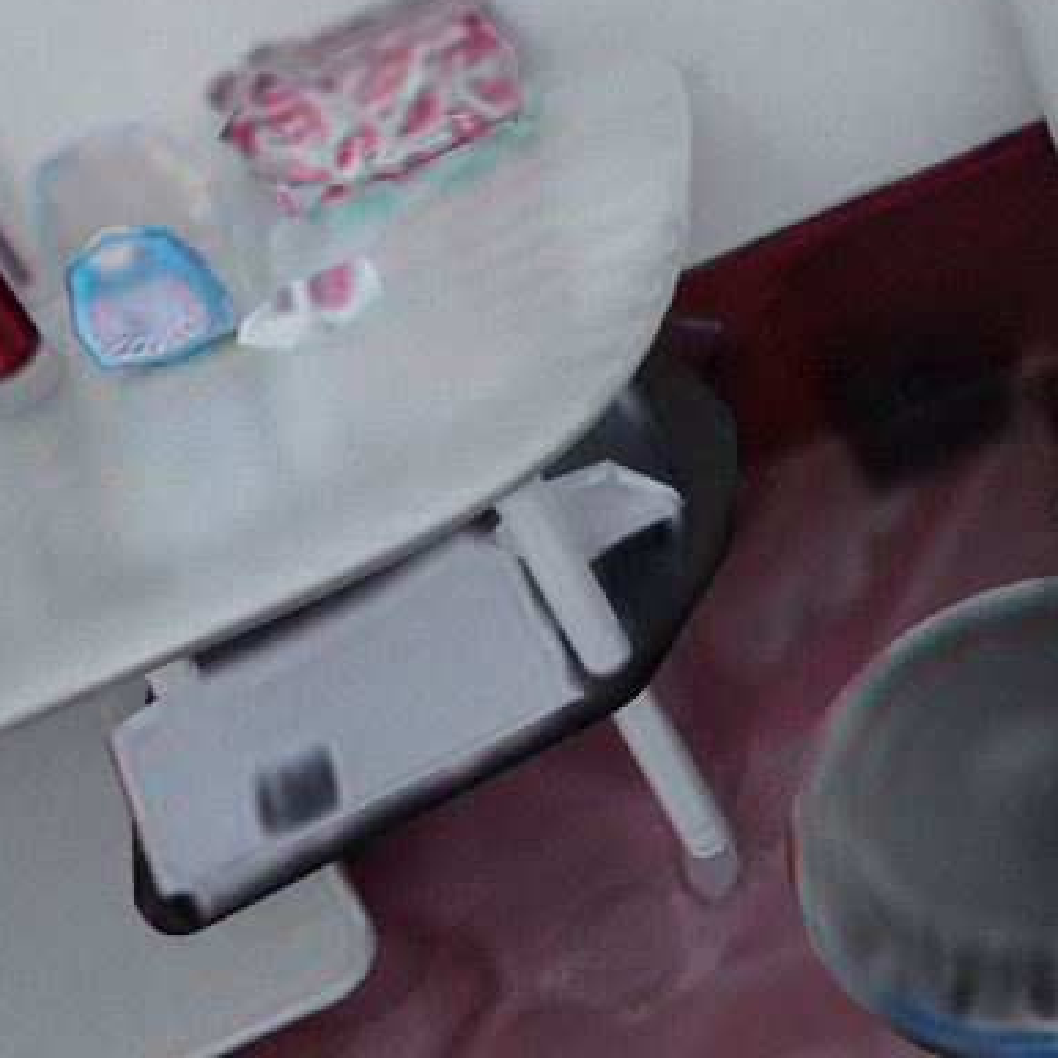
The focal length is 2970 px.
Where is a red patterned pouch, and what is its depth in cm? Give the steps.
Pixel: (387, 127)
Opposite edges: (241, 156), (515, 55)
Size in the image = √((515 - 241)² + (156 - 55)²) = 292 px
Real size ≈ 20.9 cm
Distance from the camera = focal length × real size / size in the image = 2970 × 20.9 / 292 = 212.6 cm
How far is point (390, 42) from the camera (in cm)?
211.6
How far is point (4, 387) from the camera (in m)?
2.119
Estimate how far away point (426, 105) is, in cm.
214.5
